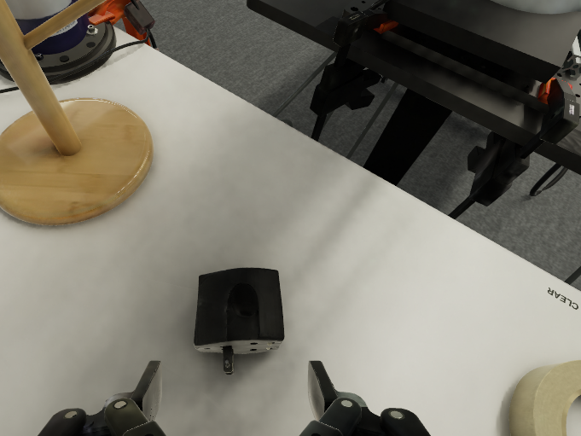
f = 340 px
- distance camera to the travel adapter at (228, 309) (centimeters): 23.4
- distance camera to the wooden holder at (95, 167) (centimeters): 31.3
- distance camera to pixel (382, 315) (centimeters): 30.4
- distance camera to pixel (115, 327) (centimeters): 26.0
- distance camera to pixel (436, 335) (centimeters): 30.4
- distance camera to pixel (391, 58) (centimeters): 44.8
